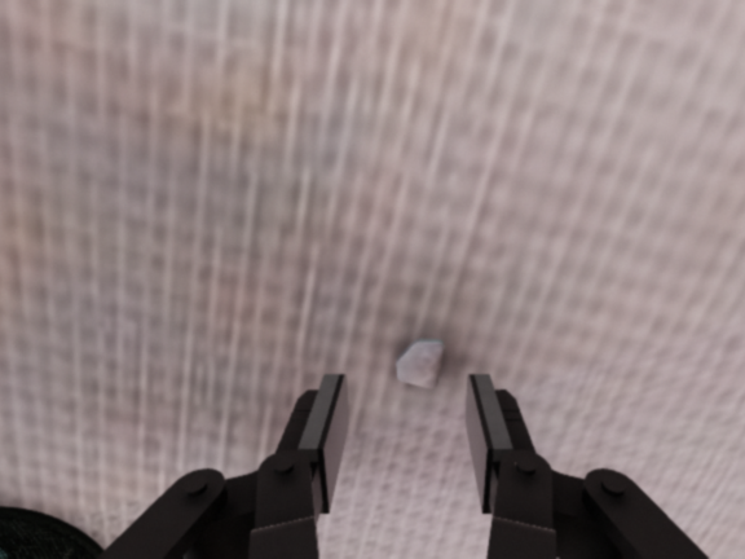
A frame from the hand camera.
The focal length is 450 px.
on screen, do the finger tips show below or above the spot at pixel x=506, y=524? above
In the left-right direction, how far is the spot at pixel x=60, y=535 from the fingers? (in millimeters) 151 mm left
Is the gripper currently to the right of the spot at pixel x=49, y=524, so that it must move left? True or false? true
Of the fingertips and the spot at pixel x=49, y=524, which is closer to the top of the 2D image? the fingertips
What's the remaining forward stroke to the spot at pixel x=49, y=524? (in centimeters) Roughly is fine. 2 cm
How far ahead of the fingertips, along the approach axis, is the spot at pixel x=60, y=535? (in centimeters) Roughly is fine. 2 cm
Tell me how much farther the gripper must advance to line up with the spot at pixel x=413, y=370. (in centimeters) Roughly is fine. 2 cm
